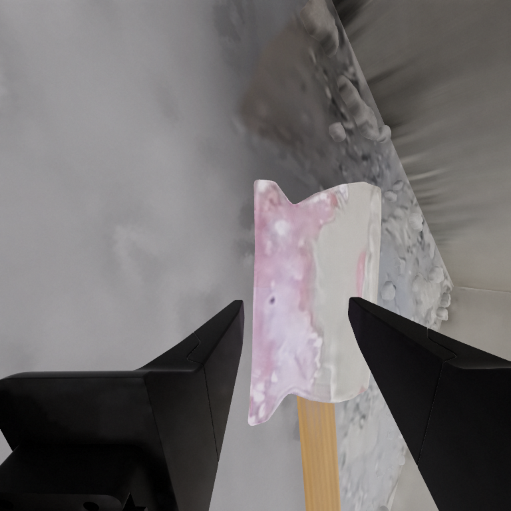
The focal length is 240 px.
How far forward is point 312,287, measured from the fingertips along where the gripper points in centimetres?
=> approx. 4.1 centimeters
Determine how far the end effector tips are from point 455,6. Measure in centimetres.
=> approx. 25.1 centimeters
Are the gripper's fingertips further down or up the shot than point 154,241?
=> down
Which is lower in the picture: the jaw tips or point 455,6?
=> the jaw tips
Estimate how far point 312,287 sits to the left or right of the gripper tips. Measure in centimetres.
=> right 1.6 centimeters
